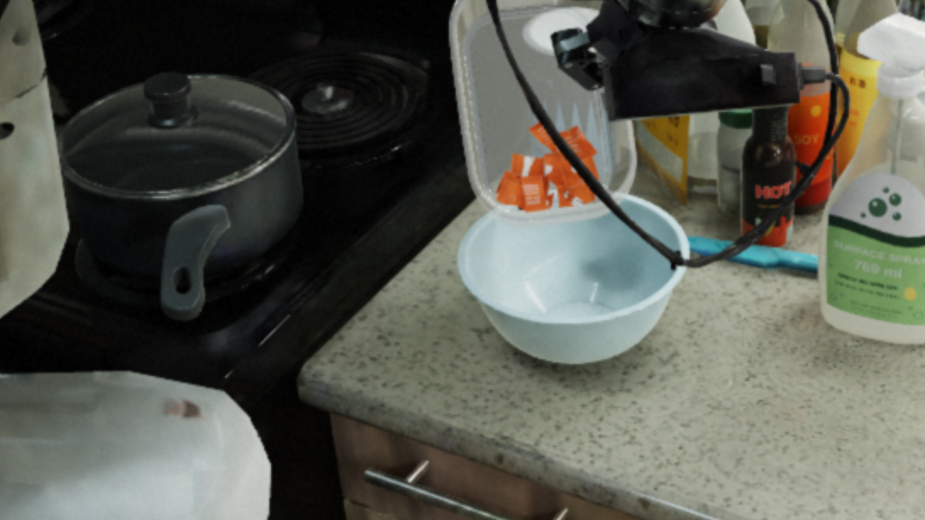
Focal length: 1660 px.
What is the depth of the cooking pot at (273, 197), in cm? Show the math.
Real span ≈ 16.5 cm
Edge pixels: (94, 255), (298, 217)
Span in pixels = √((298 − 94)² + (255 − 217)²) = 208 px
Depth = focal length × real span ÷ span in pixels = 1660 × 16.5 ÷ 208 = 131.7 cm
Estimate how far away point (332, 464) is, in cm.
143.1
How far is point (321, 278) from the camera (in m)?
1.354
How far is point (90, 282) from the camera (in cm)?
136.8
